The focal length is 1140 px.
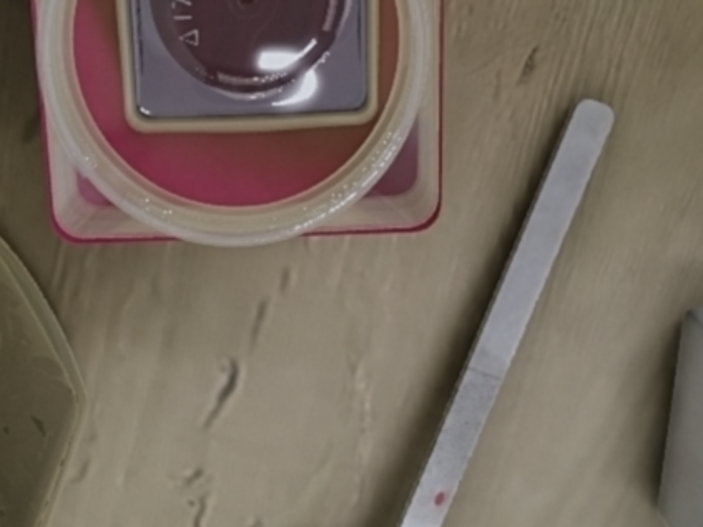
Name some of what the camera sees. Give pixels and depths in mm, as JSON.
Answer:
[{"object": "pink container", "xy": [178, 77], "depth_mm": 252}]

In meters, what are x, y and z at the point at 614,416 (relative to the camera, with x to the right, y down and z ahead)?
(0.063, 0.037, 0.285)

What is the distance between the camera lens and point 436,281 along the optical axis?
27.2 centimetres

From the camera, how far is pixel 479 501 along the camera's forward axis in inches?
11.40

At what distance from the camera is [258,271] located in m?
0.268

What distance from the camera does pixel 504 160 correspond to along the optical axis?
265 mm

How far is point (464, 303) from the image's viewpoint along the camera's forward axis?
27.4 centimetres

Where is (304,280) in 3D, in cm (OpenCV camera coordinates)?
(-1.1, 0.4, 27.0)

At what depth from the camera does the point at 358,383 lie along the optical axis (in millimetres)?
278

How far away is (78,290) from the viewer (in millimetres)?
266

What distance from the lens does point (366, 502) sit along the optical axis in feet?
0.944
